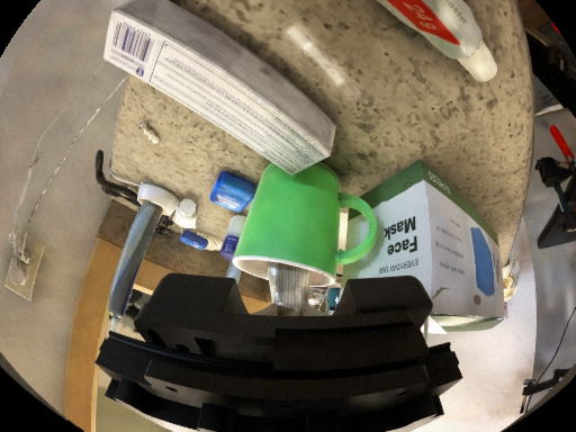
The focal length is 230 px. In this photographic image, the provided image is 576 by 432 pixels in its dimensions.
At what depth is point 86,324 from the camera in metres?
0.262

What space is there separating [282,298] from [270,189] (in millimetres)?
76

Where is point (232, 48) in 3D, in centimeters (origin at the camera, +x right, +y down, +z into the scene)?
(-2.8, -8.5, 9.1)

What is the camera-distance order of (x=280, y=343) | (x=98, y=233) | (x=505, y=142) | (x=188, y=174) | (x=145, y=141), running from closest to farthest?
1. (x=280, y=343)
2. (x=505, y=142)
3. (x=145, y=141)
4. (x=188, y=174)
5. (x=98, y=233)

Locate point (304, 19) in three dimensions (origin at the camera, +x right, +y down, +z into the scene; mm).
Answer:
(8, -94, 80)

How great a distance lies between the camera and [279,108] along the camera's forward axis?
0.340 ft

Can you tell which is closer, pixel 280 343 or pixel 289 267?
pixel 280 343

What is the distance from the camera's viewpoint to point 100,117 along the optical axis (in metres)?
0.353

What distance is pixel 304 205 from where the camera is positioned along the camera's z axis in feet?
0.483

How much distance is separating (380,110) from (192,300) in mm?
135

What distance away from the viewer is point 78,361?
22.4 centimetres

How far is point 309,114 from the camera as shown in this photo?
11.8 centimetres

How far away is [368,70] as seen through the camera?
0.321ft

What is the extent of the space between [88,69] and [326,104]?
63.2 cm

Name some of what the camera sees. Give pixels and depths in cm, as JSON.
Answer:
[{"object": "green cup", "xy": [294, 221], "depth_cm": 14.1}, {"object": "white round charger", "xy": [155, 192], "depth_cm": 25.5}, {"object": "long white toothpaste box", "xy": [285, 111], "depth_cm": 10.6}, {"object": "electric toothbrush", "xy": [147, 215], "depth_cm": 24.9}]

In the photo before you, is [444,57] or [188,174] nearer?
[444,57]

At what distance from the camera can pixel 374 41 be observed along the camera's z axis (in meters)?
0.082

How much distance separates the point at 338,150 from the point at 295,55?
0.253 feet
